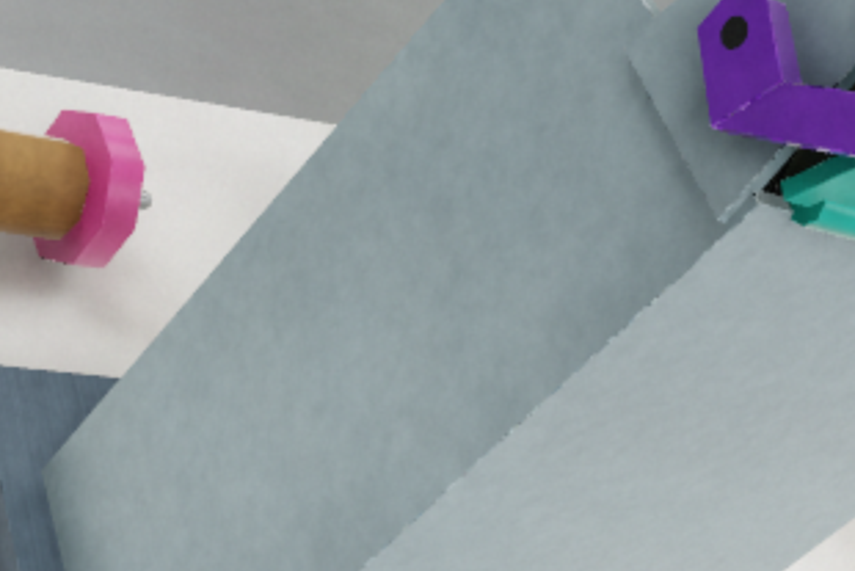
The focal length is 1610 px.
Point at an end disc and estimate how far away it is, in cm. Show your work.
Position in the image: (111, 177)
Opposite edges: (83, 267), (99, 113)
Span in pixels = sqrt((99 - 83)^2 + (267 - 113)^2) = 155 px
Actual span: about 4.8 cm
Depth = focal length * actual span / span in pixels = 1610 * 4.8 / 155 = 49.9 cm
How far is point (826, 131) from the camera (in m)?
0.262
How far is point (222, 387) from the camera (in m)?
0.386
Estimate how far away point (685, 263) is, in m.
0.290
